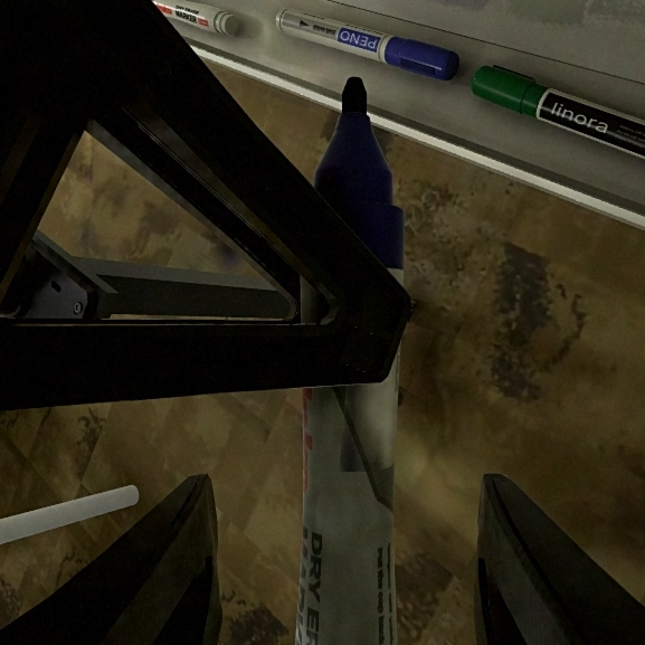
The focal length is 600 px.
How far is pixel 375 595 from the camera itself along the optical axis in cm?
9.3

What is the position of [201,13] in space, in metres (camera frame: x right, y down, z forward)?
(-0.086, -0.222, 0.415)

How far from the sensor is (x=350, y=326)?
89 mm

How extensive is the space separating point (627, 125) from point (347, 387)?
242 mm

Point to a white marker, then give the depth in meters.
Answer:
[200,13], 0.415 meters

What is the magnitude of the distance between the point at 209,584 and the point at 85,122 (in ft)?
0.25

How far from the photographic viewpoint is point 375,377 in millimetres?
89

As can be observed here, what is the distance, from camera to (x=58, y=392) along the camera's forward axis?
0.228 feet

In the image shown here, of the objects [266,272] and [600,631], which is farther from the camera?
[266,272]

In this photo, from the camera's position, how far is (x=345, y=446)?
0.302ft

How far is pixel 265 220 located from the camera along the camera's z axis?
0.08 m

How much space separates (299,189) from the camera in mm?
83

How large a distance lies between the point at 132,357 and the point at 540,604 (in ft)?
0.18

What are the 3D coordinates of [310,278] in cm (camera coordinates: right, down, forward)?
(-0.2, -0.7, 8.7)

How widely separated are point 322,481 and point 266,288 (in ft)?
2.33

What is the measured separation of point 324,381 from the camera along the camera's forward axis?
8.6 cm

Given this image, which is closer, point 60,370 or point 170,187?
point 60,370
